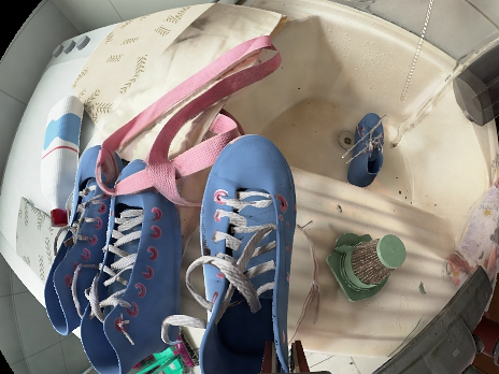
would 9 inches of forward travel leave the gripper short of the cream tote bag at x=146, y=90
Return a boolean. False
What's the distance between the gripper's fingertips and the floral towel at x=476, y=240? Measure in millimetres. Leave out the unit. 413
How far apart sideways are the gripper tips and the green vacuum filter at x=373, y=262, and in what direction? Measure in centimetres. 10.9 right
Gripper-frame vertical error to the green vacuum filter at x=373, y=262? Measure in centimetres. 2.8 up
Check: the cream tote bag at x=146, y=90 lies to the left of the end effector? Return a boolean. True
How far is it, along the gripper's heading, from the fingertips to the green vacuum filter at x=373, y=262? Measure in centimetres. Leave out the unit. 11.3
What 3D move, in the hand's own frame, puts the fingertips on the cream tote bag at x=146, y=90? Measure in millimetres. 203 left, 271 up, 142 forward
